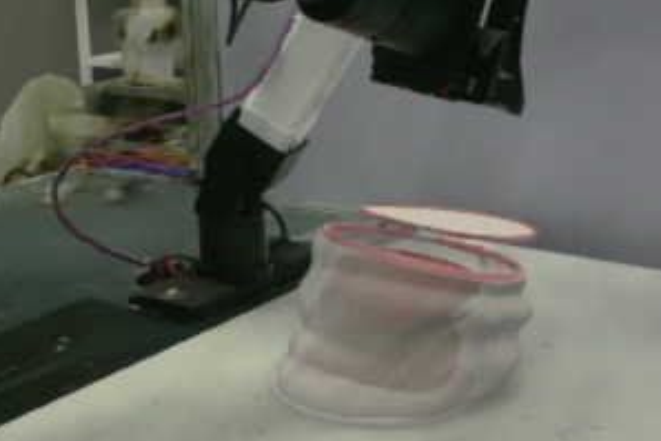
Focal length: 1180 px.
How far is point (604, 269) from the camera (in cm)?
109.4
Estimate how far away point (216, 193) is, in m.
1.031
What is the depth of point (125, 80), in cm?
198.0
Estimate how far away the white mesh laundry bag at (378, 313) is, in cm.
82.9
